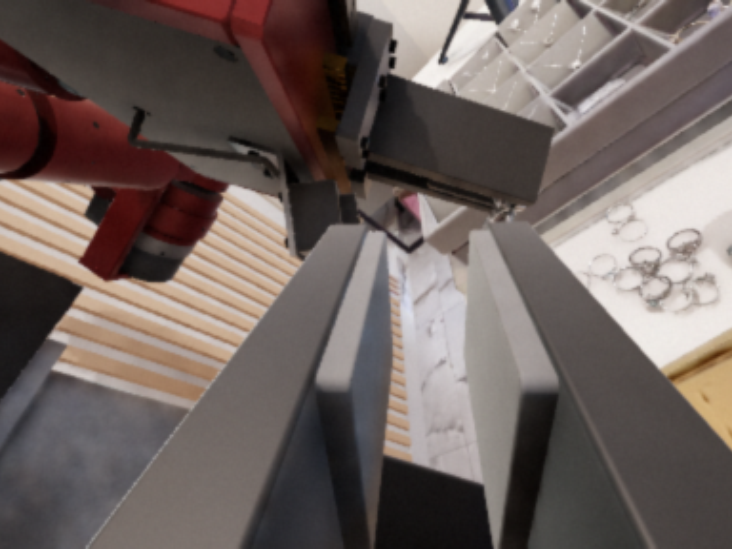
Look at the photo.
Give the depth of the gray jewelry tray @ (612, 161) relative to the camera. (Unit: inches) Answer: 11.1 in.
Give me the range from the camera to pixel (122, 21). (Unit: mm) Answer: 80 mm.
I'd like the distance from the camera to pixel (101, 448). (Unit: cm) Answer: 30.9 cm.
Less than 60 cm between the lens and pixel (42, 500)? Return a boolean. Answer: True
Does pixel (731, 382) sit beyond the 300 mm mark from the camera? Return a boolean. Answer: False
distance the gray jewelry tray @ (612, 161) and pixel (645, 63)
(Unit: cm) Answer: 7.7 cm.
